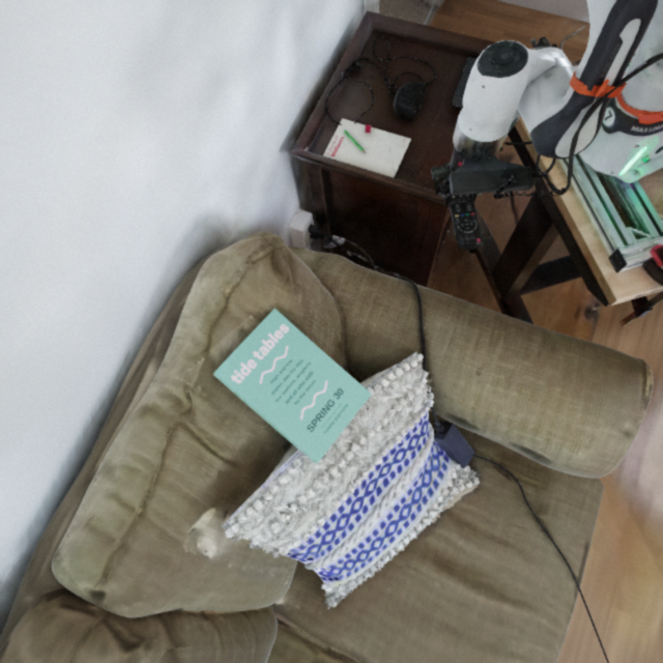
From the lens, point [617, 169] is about 104.2 cm away.
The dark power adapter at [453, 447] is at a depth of 110.6 cm.
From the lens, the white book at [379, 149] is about 125.0 cm away.
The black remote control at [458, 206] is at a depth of 104.1 cm.
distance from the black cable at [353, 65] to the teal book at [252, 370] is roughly 91.5 cm
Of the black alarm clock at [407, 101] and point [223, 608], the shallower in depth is point [223, 608].
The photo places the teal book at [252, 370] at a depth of 87.6 cm.
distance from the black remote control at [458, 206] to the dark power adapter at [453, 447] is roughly 51.5 cm
